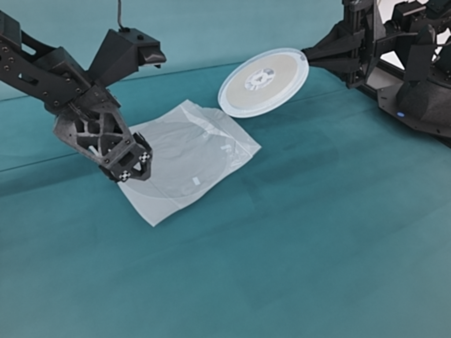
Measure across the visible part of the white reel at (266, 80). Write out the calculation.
Actual span ~ 17.5 cm
Edge pixels: (221, 107), (306, 58)
Span in pixels = sqrt((306 - 221)**2 + (107 - 58)**2) = 98 px
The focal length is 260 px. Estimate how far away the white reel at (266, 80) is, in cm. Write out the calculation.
Depth = focal length * actual span / span in pixels = 260 * 17.5 / 98 = 46.4 cm
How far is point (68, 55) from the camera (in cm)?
24.9
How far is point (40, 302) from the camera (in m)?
0.273
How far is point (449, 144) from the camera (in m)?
0.498
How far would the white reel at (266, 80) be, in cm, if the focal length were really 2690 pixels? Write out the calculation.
Depth = focal length * actual span / span in pixels = 2690 * 17.5 / 98 = 480.4 cm
